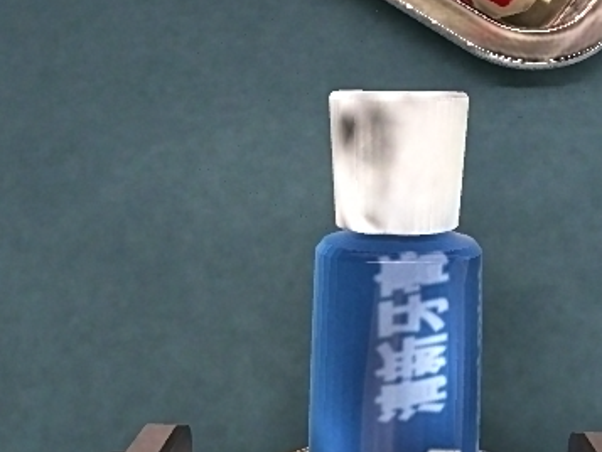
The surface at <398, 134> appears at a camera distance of 0.165m.
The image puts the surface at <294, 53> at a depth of 0.296m.
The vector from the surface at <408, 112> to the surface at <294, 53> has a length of 0.139m.
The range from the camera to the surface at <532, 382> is 0.252m.
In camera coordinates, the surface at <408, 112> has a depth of 0.164m.
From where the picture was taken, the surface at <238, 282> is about 0.270m away.
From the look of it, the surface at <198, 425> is 0.257m from the camera.
